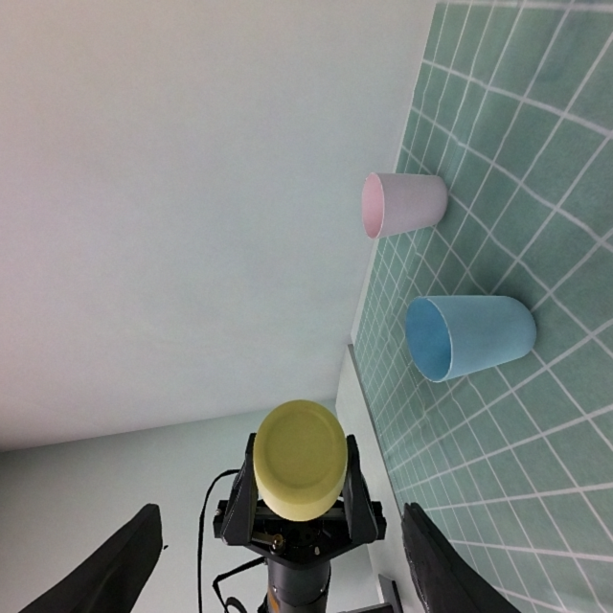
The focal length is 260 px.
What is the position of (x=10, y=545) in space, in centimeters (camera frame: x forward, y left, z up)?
(108.3, 121.6, -98.0)

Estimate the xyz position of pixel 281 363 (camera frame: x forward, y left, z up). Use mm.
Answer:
(958, 92, -207)

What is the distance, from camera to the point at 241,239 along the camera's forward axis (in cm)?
49.5

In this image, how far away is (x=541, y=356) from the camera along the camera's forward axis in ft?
0.71

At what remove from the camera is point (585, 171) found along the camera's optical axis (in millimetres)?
167

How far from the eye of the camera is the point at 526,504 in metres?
0.25

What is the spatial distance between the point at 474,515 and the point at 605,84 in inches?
16.94

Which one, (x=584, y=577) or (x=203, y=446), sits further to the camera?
(x=203, y=446)

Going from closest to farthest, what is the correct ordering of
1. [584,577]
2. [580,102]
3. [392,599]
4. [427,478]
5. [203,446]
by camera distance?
[580,102] < [584,577] < [427,478] < [392,599] < [203,446]

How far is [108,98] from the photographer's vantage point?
0.31 m

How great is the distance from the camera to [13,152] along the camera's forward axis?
0.33m

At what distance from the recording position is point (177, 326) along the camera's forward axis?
2.230ft

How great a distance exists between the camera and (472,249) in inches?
10.86

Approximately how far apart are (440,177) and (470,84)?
82mm

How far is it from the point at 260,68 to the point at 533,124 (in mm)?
285

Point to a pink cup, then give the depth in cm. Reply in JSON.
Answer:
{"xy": [400, 206], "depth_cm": 28.7}

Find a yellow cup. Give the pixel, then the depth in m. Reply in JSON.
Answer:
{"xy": [289, 475], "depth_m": 0.149}

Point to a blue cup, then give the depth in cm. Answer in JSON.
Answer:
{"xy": [496, 326], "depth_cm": 20.5}

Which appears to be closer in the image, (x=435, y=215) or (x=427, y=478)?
(x=435, y=215)

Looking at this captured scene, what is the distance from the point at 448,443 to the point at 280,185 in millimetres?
456
